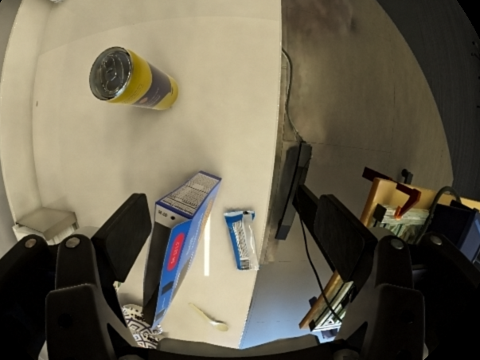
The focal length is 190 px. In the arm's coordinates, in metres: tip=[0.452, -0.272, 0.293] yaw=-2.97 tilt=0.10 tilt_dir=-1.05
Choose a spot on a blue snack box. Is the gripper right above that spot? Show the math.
Blue snack box: pixel (186, 212)
Where the gripper would land: (235, 149)
Error right in the image ≈ -0.043 m
Error up in the image ≈ -0.038 m
Image right, in the arm's axes = (cos(yaw), sin(yaw)) = (cos(-2.97), sin(-2.97)) = (-0.985, -0.171)
Image up, in the arm's axes = (-sin(yaw), cos(yaw)) = (0.171, -0.985)
Move = error right × image right + error up × image up = -0.043 × (-0.985, -0.171) + (-0.038) × (0.171, -0.985) = (0.036, 0.045) m
Goal = tip + move = (0.452, -0.272) + (0.036, 0.045) = (0.488, -0.227) m
Length of the move = √(0.036² + 0.045²) = 0.058 m
Lined up (within 0.02 m)? 0.058 ≥ 0.02, so no
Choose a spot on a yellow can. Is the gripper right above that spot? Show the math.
Yellow can: pixel (109, 81)
Where the gripper would land: (235, 149)
Error right in the image ≈ -0.117 m
Error up in the image ≈ 0.084 m
Image right, in the arm's axes = (cos(yaw), sin(yaw)) = (cos(-2.97), sin(-2.97)) = (-0.985, -0.171)
Image up, in the arm's axes = (-sin(yaw), cos(yaw)) = (0.171, -0.985)
Move = error right × image right + error up × image up = -0.117 × (-0.985, -0.171) + 0.084 × (0.171, -0.985) = (0.130, -0.063) m
Goal = tip + move = (0.452, -0.272) + (0.130, -0.063) = (0.582, -0.335) m
Length of the move = √(0.130² + (-0.063)²) = 0.144 m
Lined up (within 0.02 m)? 0.144 ≥ 0.02, so no
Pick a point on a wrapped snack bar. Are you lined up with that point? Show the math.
Wrapped snack bar: pixel (246, 252)
Where the gripper would land: (235, 149)
Error right in the image ≈ 0.022 m
Error up in the image ≈ -0.176 m
Image right, in the arm's axes = (cos(yaw), sin(yaw)) = (cos(-2.97), sin(-2.97)) = (-0.985, -0.171)
Image up, in the arm's axes = (-sin(yaw), cos(yaw)) = (0.171, -0.985)
Move = error right × image right + error up × image up = 0.022 × (-0.985, -0.171) + (-0.176) × (0.171, -0.985) = (-0.052, 0.170) m
Goal = tip + move = (0.452, -0.272) + (-0.052, 0.170) = (0.400, -0.102) m
Length of the move = √((-0.052)² + 0.170²) = 0.178 m
Lined up (within 0.02 m)? 0.178 ≥ 0.02, so no
